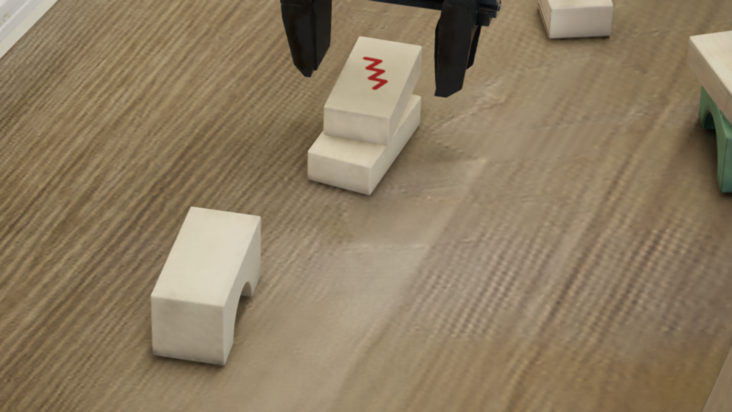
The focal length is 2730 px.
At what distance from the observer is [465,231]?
3.770ft

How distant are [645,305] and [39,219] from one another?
25.7 centimetres

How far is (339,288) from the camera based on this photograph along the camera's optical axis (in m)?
1.11

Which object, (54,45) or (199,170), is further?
(54,45)

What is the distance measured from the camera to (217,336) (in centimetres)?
106.3

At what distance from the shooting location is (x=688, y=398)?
106.3 centimetres

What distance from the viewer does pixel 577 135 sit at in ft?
3.97

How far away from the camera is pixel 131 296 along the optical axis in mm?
1107

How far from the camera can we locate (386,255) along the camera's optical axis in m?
1.13

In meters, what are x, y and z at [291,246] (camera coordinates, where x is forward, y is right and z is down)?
(1.137, -0.031, 0.017)

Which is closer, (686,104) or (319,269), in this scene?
(319,269)

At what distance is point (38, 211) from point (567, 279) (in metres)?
0.23

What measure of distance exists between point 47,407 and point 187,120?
0.20 m

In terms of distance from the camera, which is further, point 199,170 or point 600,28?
point 600,28

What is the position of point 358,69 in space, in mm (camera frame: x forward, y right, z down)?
(1193, -3, -60)

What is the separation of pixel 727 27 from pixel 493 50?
0.373ft

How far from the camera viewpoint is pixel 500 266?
1130mm
